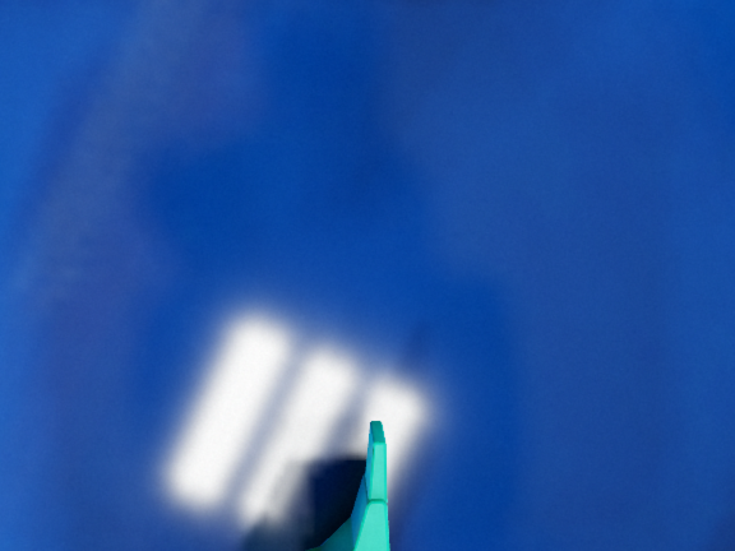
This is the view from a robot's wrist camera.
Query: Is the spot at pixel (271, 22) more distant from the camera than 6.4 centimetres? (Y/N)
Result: Y.
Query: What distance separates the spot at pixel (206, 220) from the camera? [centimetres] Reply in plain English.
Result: The spot at pixel (206, 220) sits 11.9 centimetres from the camera.
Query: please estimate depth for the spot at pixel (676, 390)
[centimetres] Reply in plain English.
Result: The spot at pixel (676, 390) has a depth from the camera of 12.8 centimetres.
